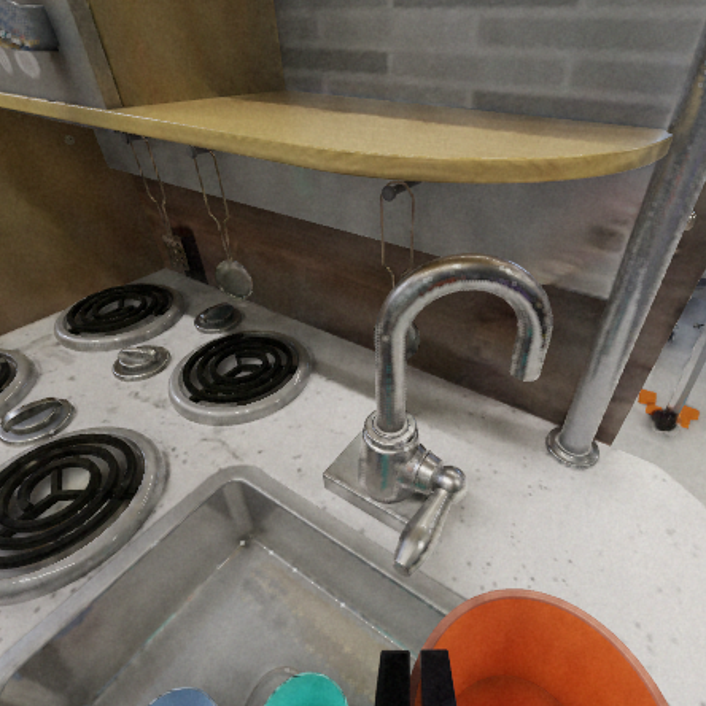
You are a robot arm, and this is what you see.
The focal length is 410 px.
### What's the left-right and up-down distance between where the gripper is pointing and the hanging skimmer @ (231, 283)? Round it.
Shift 19 centimeters to the left and 15 centimeters up.

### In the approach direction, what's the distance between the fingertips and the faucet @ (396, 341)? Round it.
12 centimeters forward.

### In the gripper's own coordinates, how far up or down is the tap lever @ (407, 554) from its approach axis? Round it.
In the gripper's own frame, the vertical correction needed to align with the tap lever @ (407, 554) is 3 centimeters down.

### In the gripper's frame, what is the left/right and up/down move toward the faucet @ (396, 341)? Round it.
Correction is 1 centimeter to the left and 8 centimeters up.

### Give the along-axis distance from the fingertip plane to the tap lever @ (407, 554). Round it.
Around 13 centimeters to go.

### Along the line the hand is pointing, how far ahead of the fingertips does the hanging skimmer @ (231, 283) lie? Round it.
32 centimeters in the pointing direction.

